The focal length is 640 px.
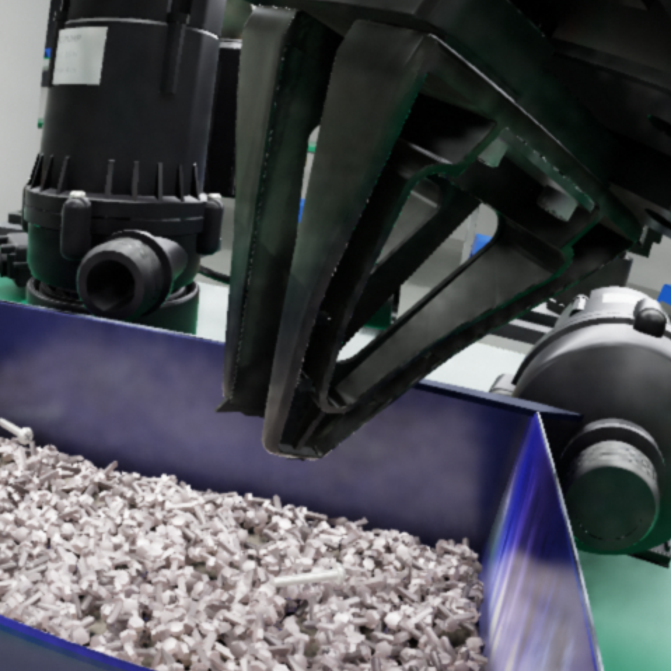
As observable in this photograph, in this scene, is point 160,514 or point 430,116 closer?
point 430,116

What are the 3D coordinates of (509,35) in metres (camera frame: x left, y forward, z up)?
(-0.022, 0.074, 0.039)

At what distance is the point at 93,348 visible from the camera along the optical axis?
0.632 feet

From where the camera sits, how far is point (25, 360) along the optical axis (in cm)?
19.8

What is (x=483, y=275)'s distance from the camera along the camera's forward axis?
4.59 inches

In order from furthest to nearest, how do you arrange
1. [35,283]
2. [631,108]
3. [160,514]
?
[35,283], [160,514], [631,108]

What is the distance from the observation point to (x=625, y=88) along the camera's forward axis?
74 mm

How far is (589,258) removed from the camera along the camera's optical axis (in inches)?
4.44

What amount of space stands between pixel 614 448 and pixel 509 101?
4.20 inches

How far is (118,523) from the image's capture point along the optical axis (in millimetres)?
170

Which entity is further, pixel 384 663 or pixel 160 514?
pixel 160 514

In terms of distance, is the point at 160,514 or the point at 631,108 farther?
the point at 160,514

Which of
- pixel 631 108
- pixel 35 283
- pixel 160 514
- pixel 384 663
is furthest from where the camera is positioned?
pixel 35 283

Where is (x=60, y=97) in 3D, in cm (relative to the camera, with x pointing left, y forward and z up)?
(9.9, 20.9, 8.9)

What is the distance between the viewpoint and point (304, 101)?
10.4cm

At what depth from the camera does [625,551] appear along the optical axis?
7.13 inches

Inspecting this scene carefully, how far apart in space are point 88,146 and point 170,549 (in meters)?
0.141

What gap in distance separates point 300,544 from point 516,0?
14.3 centimetres

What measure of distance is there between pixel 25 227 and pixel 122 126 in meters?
0.073

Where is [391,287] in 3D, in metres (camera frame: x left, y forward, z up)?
(-0.012, 0.135, 0.010)

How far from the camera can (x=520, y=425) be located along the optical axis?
176 mm

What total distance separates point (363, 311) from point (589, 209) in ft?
0.172

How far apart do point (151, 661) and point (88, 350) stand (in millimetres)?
101
